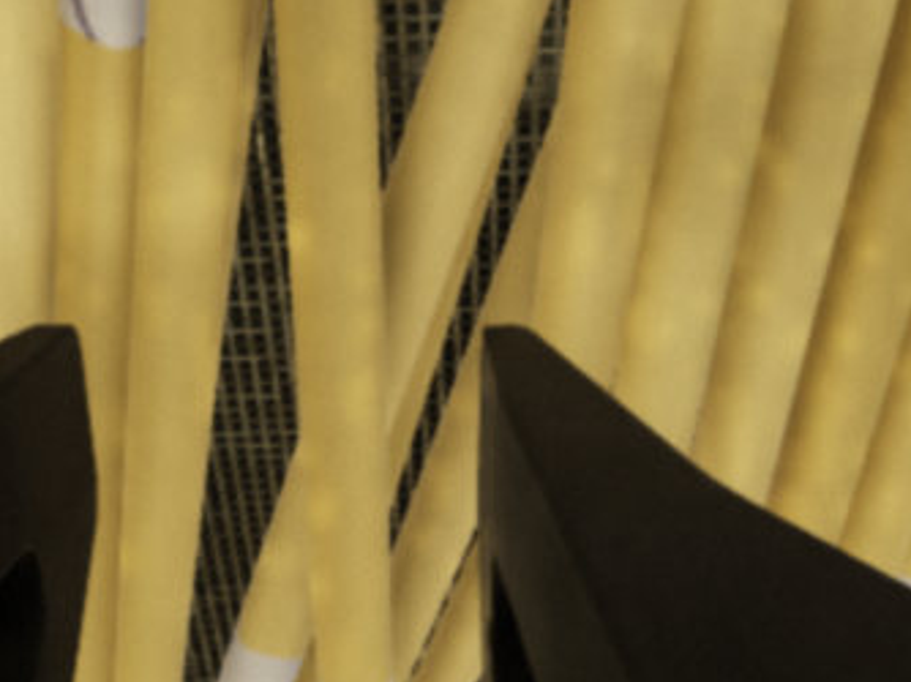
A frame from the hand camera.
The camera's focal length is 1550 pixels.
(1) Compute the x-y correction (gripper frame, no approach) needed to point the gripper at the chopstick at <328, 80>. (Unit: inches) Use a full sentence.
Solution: The gripper is lined up with the chopstick at <328, 80> once it moves 0.1in to the right and 0.7in up.
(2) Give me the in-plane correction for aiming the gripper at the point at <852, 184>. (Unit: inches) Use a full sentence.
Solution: Pointing the fingers straight at the point at <852, 184> calls for a shift of 1.5in to the right and 0.3in up.
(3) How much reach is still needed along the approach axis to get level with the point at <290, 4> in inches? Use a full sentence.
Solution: The forward distance from the fingertips along the approach axis to the point at <290, 4> is 0.4in.
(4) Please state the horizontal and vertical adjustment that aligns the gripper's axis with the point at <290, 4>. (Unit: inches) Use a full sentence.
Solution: Aiming the tool tip at the point at <290, 4> without moving forward requires 0.0in to the right and 0.9in up.
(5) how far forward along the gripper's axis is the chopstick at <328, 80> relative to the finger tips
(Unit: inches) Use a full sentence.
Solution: Counting only the direction the gripper points, the chopstick at <328, 80> is ahead of the jaw tips by 0.4in.
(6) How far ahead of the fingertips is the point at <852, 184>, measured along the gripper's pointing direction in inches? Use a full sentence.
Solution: The axial distance from the jaws to the point at <852, 184> is 0.7in.
